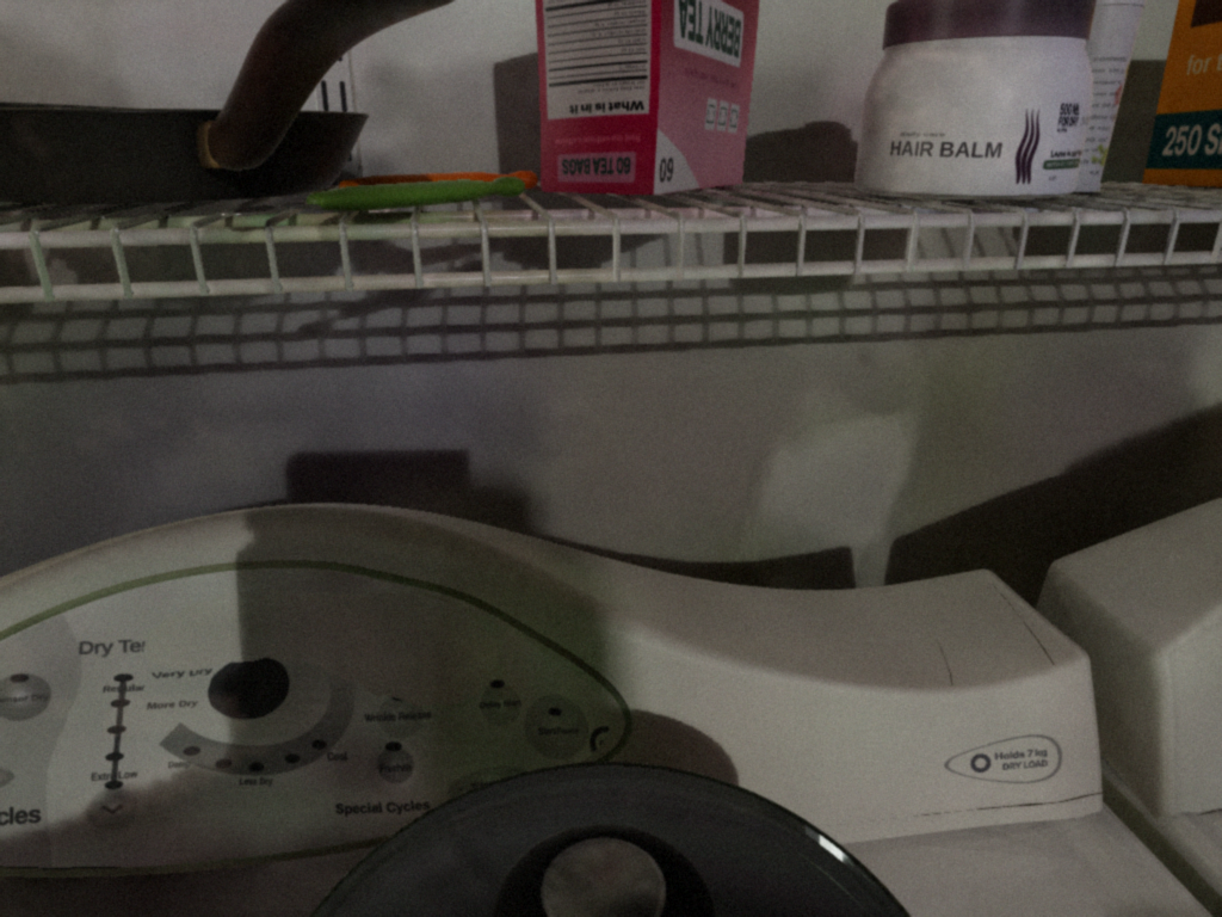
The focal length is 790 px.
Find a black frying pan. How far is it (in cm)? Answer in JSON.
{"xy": [78, 146], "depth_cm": 28.6}
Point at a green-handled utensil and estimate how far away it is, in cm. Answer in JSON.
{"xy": [375, 194], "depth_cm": 30.4}
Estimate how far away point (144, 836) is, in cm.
35.6
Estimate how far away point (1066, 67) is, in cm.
34.1
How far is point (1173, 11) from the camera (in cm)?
64.8
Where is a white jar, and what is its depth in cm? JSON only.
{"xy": [1013, 127], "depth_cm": 34.3}
